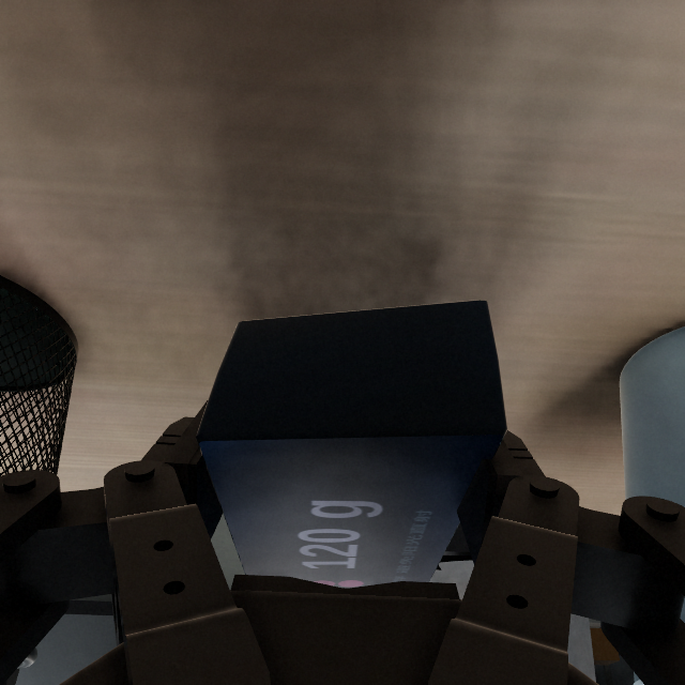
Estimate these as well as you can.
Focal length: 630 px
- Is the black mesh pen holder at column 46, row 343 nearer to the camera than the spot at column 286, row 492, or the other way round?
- The spot at column 286, row 492
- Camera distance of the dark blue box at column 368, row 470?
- Around 125 mm
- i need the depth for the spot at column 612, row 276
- Around 184 mm
